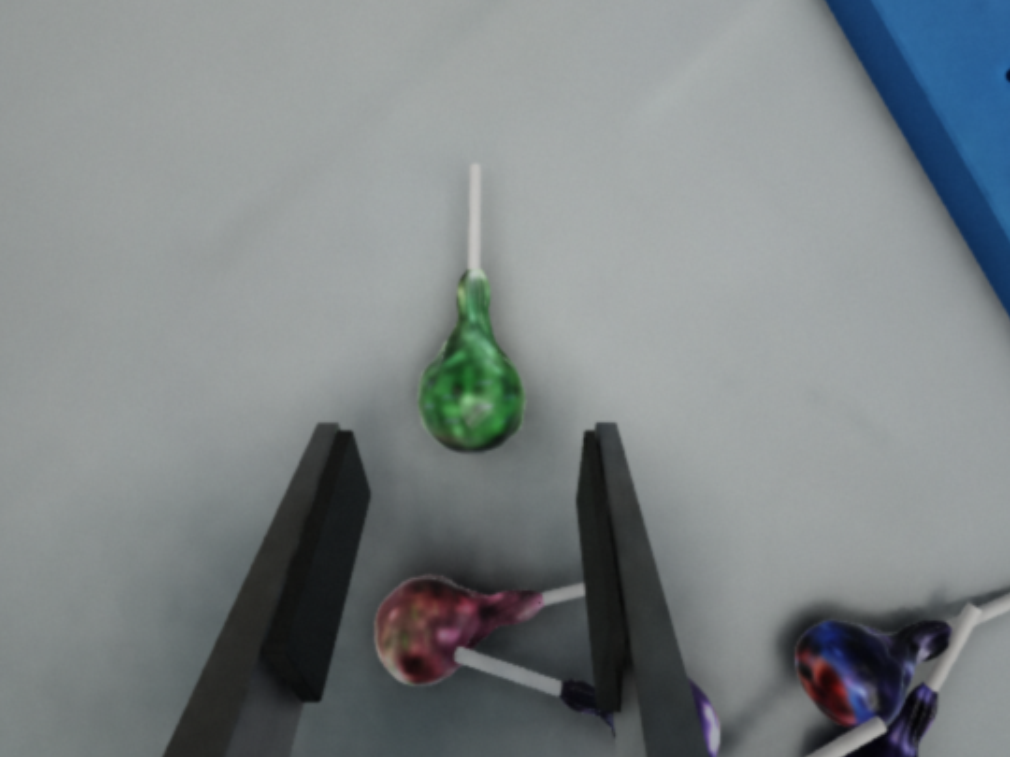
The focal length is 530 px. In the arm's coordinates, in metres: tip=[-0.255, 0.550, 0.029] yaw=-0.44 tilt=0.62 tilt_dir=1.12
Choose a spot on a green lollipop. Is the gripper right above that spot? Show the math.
Green lollipop: at (470, 374)
Where the gripper would land: (476, 440)
Offset right in the image ≈ -0.002 m
Offset up in the image ≈ 0.016 m
Image right, in the arm's axes = (cos(yaw), sin(yaw)) = (cos(-0.44), sin(-0.44)) = (0.905, -0.426)
Image up, in the arm's axes = (-sin(yaw), cos(yaw)) = (0.426, 0.905)
Move = offset right × image right + offset up × image up = -0.002 × (0.905, -0.426) + 0.016 × (0.426, 0.905) = (0.005, 0.015) m
Goal = tip + move = (-0.255, 0.550) + (0.005, 0.015) = (-0.250, 0.565) m
Length of the move = √(0.005² + 0.015²) = 0.016 m
Lined up (within 0.02 m)? 0.016 < 0.02, so yes
